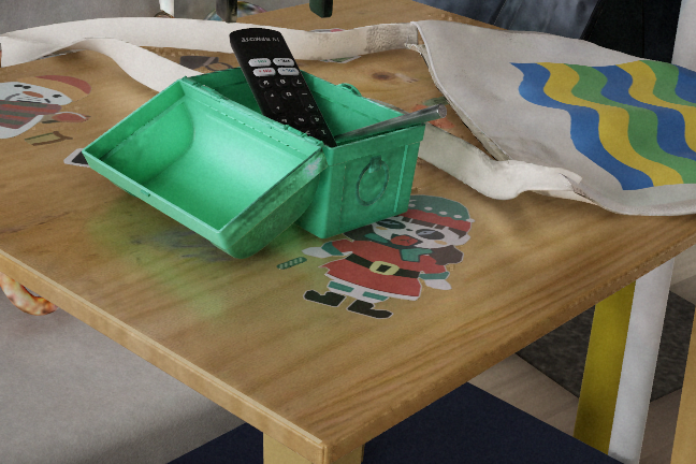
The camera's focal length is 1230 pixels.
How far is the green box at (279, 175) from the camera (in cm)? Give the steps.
Actual size ≈ 18.1 cm
Endpoints: (114, 125), (402, 212)
Size in the image = √((402 - 114)² + (212 - 125)²) = 301 px
Distance from the camera = focal length · actual size / size in the image = 1230 · 18.1 / 301 = 74.0 cm
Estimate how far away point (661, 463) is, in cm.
216.1
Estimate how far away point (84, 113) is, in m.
0.85
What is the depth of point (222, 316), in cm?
61.9
